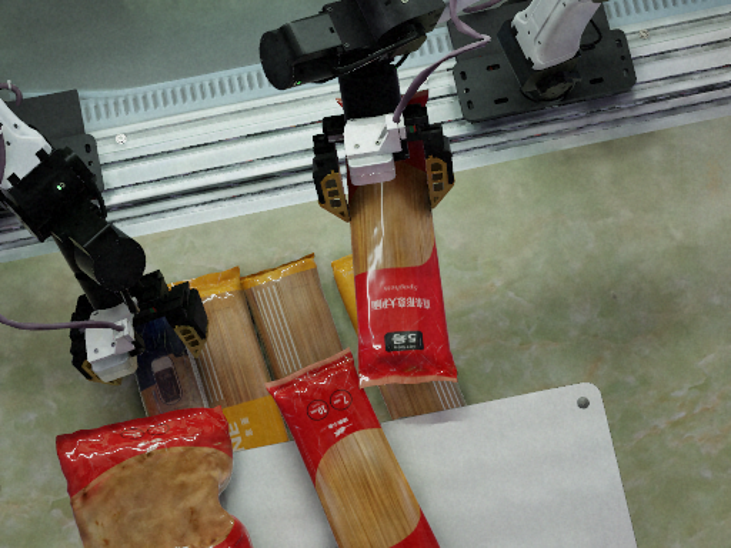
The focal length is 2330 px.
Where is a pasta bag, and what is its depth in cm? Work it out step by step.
Location: (296, 346)
Edges: (257, 329), (328, 305)
Apparent span = √((328 − 257)² + (329 − 305)²) = 75 px
True span ≈ 8.2 cm
Distance = focal length × true span / apparent span = 2330 × 8.2 / 75 = 254.7 cm
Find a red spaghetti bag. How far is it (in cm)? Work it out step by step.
Location: (313, 407)
Edges: (312, 483), (390, 447)
Apparent span = √((390 − 312)² + (483 − 447)²) = 86 px
True span ≈ 8.0 cm
Distance = focal length × true span / apparent span = 2330 × 8.0 / 86 = 216.7 cm
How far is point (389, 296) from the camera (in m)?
2.213
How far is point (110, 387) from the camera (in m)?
2.564
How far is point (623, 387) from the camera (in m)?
2.573
